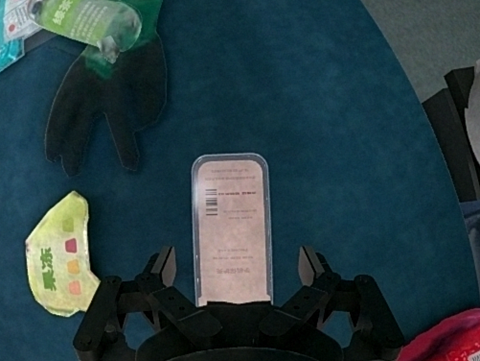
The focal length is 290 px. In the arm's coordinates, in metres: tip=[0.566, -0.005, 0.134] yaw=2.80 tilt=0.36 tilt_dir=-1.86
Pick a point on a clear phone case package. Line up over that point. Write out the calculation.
Clear phone case package: at (217, 242)
Spot straight below the gripper: (237, 247)
Offset right in the picture: about -0.017 m
Offset up in the picture: about 0.004 m
Picture right, in the arm's axes = (cos(yaw), sin(yaw)) = (cos(2.80), sin(2.80)) = (-0.942, 0.335)
Picture up, in the arm's axes = (-sin(yaw), cos(yaw)) = (-0.335, -0.942)
Move = offset right * picture right + offset up * picture up = -0.017 * (-0.942, 0.335) + 0.004 * (-0.335, -0.942) = (0.015, -0.009) m
Target = tip + move = (0.566, -0.005) + (0.015, -0.009) = (0.581, -0.014) m
Distance to move = sqrt(0.015^2 + (-0.009)^2) = 0.017 m
Lined up to begin with (within 0.02 m)? 0.017 < 0.02, so yes
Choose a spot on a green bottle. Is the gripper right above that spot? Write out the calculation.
Green bottle: at (102, 13)
Spot straight below the gripper: (237, 247)
Offset right in the picture: about -0.124 m
Offset up in the picture: about 0.201 m
Picture right, in the arm's axes = (cos(yaw), sin(yaw)) = (cos(2.80), sin(2.80)) = (-0.942, 0.335)
Picture up, in the arm's axes = (-sin(yaw), cos(yaw)) = (-0.335, -0.942)
Move = offset right * picture right + offset up * picture up = -0.124 * (-0.942, 0.335) + 0.201 * (-0.335, -0.942) = (0.049, -0.231) m
Target = tip + move = (0.566, -0.005) + (0.049, -0.231) = (0.615, -0.236) m
Distance to move = sqrt(0.049^2 + (-0.231)^2) = 0.236 m
Lined up (within 0.02 m)? 0.236 >= 0.02, so no
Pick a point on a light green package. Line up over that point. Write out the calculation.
Light green package: at (58, 242)
Spot straight below the gripper: (237, 247)
Offset right in the picture: about -0.167 m
Offset up in the picture: about -0.005 m
Picture right, in the arm's axes = (cos(yaw), sin(yaw)) = (cos(2.80), sin(2.80)) = (-0.942, 0.335)
Picture up, in the arm's axes = (-sin(yaw), cos(yaw)) = (-0.335, -0.942)
Move = offset right * picture right + offset up * picture up = -0.167 * (-0.942, 0.335) + (-0.005) * (-0.335, -0.942) = (0.159, -0.051) m
Target = tip + move = (0.566, -0.005) + (0.159, -0.051) = (0.725, -0.056) m
Distance to move = sqrt(0.159^2 + (-0.051)^2) = 0.167 m
Lined up to begin with (within 0.02 m)? 0.167 >= 0.02, so no
